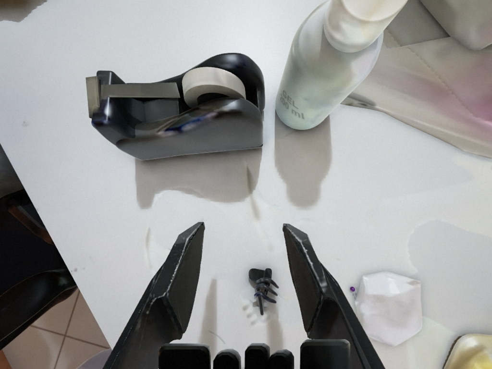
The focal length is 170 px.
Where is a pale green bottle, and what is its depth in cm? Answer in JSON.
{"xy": [318, 76], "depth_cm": 11.2}
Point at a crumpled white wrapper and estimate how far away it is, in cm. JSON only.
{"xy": [386, 318], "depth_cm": 16.5}
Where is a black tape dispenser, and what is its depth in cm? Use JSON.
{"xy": [214, 91], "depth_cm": 11.2}
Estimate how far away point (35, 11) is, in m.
0.195
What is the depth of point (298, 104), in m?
0.144
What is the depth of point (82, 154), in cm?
18.6
